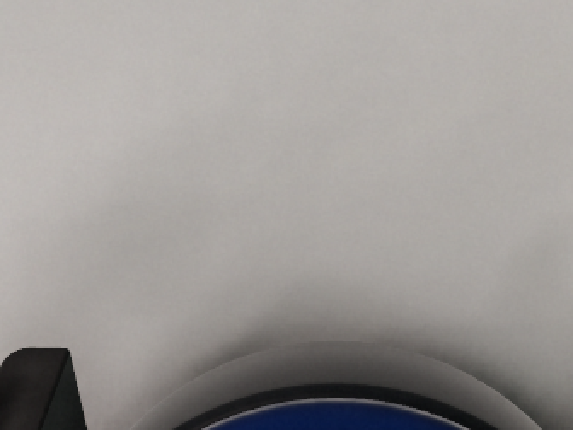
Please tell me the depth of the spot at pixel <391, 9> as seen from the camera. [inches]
5.7 in, roughly.
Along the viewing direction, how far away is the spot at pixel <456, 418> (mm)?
The camera is 108 mm from the spot at pixel <456, 418>.
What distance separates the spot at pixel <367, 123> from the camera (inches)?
Estimated at 5.6 in.
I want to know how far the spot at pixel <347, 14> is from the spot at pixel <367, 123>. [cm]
About 1.9 cm, straight-line.
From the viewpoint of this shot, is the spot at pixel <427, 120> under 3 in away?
no
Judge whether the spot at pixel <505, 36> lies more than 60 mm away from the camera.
yes
